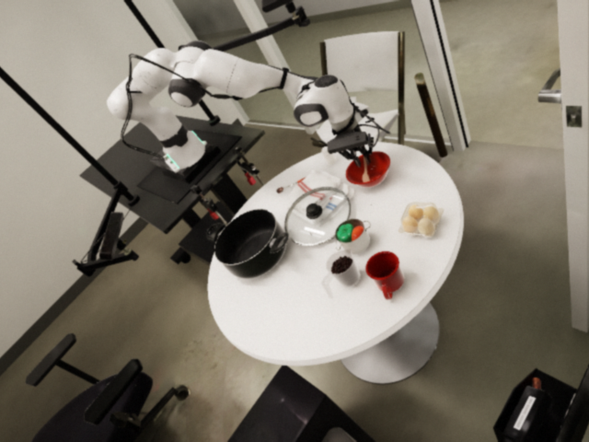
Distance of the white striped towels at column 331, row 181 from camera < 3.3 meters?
Yes.

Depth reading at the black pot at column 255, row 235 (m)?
1.54 meters, roughly.

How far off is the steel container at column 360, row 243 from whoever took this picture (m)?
Estimated at 1.22 meters.

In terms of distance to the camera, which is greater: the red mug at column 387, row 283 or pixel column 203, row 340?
Pixel column 203, row 340, it's more distant.

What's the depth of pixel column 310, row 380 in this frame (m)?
That's 1.86 meters.

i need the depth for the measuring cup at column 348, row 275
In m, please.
Its depth is about 1.14 meters.

